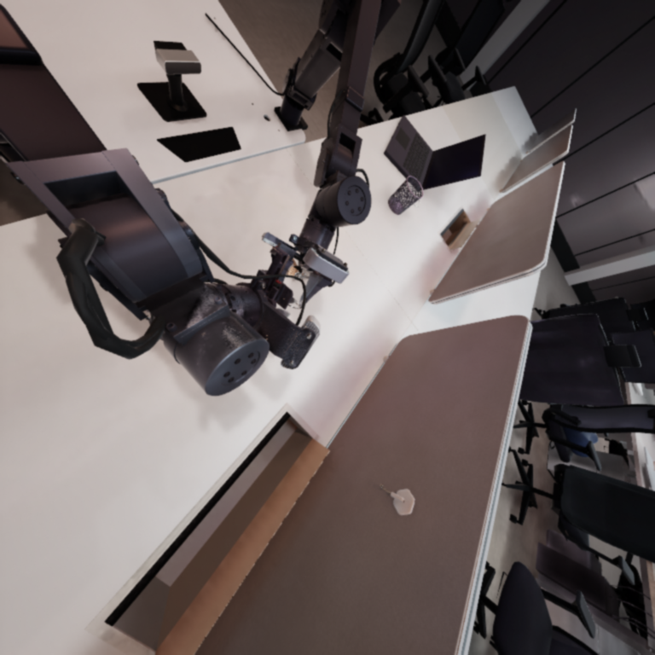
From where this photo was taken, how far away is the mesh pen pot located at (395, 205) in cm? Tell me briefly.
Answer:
Somewhere near 79.1 centimeters.
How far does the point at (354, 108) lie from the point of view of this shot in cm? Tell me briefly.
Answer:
Roughly 31.6 centimeters.
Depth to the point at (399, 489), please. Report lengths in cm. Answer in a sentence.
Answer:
It's roughly 29.5 centimeters from the lens.
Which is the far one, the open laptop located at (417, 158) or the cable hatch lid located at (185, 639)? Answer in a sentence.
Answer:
The open laptop sits farther back.
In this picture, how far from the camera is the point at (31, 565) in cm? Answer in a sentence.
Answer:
It's about 27.0 centimeters away.
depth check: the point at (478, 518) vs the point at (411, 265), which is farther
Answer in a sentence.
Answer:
The point at (411, 265) is farther.
